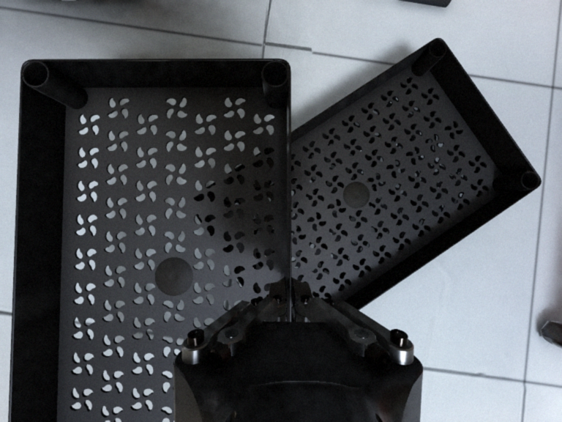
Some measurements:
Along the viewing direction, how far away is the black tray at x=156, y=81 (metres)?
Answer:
~0.201m
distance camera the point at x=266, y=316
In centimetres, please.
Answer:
~11.0cm
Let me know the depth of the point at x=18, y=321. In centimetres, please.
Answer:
~17.2cm
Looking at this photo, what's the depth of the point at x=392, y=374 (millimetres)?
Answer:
~77mm
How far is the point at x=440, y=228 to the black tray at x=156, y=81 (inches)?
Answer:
~14.4in
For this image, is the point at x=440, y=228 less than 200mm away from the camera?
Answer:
No
